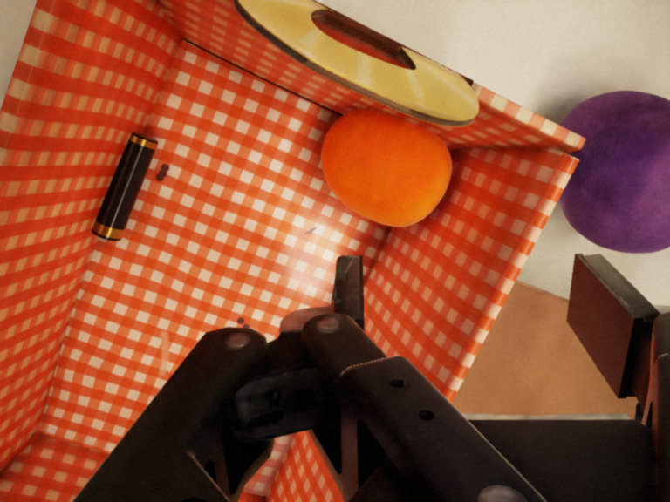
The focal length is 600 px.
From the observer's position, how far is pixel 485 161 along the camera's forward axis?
24.5 cm

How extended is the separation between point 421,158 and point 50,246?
5.93 inches

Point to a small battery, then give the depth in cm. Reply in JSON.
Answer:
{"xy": [135, 156], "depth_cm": 26.0}

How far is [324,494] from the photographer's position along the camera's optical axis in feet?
0.916

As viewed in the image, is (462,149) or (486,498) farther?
(462,149)

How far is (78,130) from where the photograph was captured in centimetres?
21.4

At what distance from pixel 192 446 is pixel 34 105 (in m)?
0.138

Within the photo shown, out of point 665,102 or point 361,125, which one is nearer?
point 361,125

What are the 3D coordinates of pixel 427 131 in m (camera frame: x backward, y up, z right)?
(-0.250, 0.050, 0.038)

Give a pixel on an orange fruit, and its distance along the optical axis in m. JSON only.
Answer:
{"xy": [408, 164], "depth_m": 0.240}

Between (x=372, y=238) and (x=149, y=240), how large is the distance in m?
0.108

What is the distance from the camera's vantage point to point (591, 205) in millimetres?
272

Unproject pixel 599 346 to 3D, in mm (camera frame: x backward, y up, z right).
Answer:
(-146, -23, 65)

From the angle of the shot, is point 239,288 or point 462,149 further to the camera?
point 239,288

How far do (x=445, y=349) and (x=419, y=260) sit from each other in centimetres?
4.9

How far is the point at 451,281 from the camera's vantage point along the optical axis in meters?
0.243

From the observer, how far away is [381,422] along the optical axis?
3.51 inches

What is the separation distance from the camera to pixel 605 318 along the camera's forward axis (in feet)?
0.469

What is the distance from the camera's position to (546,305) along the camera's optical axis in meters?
0.296
